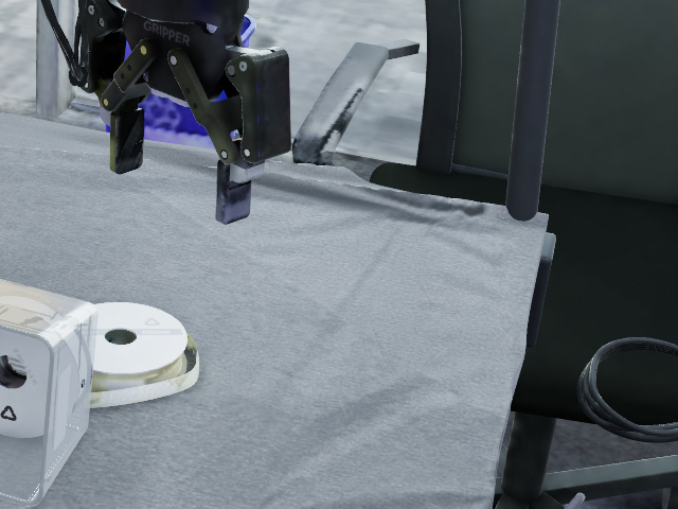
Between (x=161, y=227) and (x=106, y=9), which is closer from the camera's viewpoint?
(x=106, y=9)

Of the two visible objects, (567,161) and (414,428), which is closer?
(414,428)

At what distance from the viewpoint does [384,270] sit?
103.4cm

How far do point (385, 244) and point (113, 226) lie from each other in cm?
20.2

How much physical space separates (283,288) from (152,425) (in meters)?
0.190

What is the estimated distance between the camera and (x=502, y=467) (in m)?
1.840

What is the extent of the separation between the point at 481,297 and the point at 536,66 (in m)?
0.185

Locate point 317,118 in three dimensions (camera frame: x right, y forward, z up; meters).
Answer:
(-0.024, 1.589, 0.152)

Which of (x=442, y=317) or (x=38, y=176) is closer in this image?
(x=442, y=317)

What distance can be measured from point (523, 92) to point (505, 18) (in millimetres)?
696

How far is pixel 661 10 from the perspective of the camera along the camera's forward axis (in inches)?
68.13

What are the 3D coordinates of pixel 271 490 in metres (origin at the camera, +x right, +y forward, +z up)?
(-0.038, 0.796, -0.132)

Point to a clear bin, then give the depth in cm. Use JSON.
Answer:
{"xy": [66, 322], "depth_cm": 75.5}

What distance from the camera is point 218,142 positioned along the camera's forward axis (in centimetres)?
78.5

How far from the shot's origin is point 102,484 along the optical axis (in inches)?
30.90

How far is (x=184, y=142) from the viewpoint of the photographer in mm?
2619

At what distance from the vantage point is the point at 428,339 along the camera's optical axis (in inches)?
37.67

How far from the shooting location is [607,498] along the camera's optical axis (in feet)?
6.631
